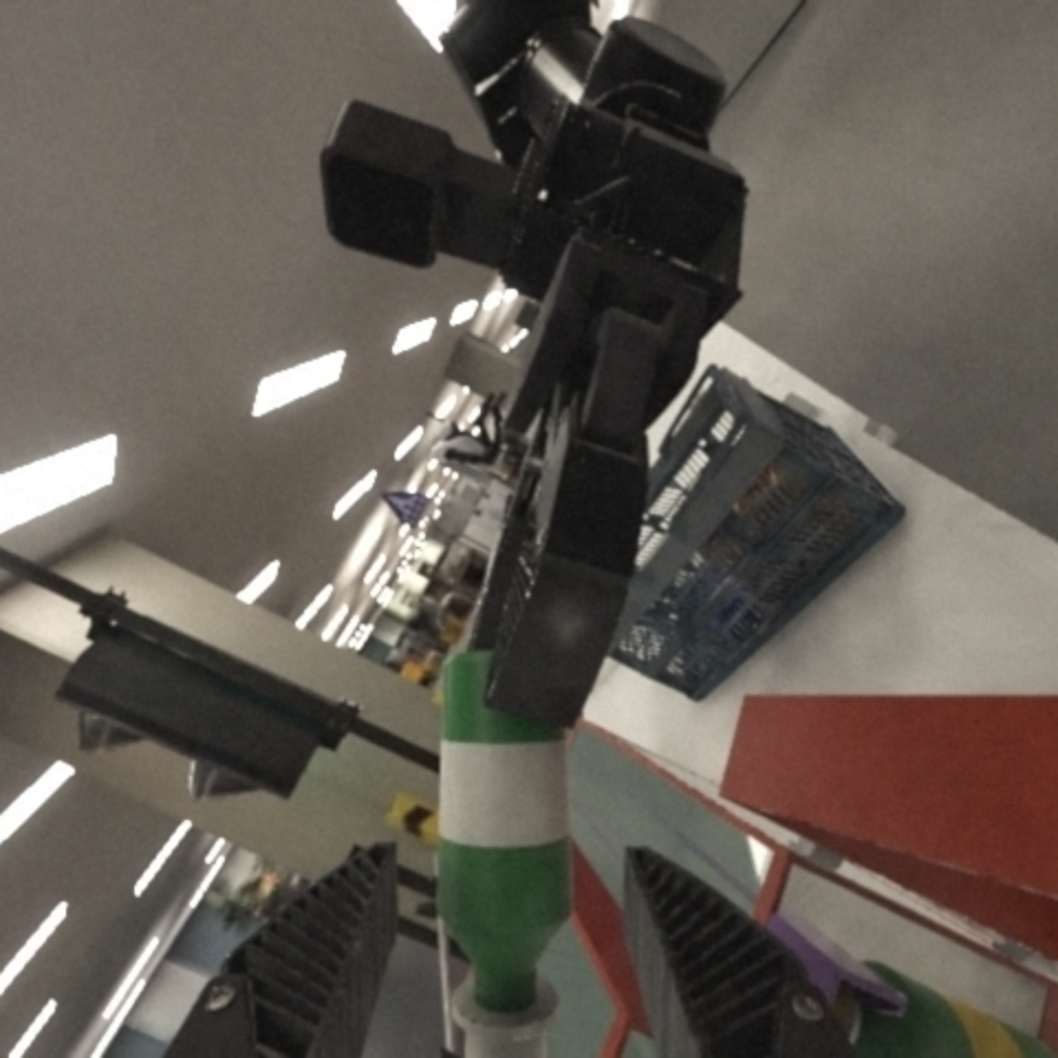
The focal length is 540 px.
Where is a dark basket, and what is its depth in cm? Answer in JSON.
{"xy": [719, 483], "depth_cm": 47.9}
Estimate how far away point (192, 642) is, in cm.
160.6
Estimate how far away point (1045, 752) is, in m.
0.117
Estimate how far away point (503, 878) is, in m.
0.143
